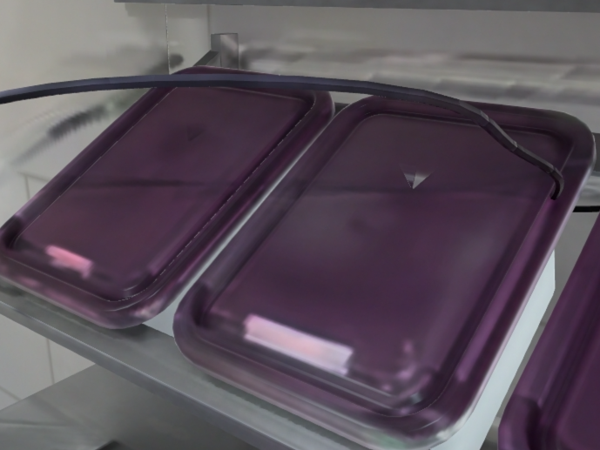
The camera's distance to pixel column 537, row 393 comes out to 21 centimeters.
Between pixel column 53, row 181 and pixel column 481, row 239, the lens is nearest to pixel column 481, row 239.
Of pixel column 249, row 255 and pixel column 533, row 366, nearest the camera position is pixel column 533, row 366.
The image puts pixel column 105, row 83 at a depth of 16 centimeters.
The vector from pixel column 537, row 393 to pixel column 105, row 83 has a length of 16 centimeters.
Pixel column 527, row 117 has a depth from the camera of 32 centimeters.
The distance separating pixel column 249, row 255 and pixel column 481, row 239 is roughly 10 centimeters.
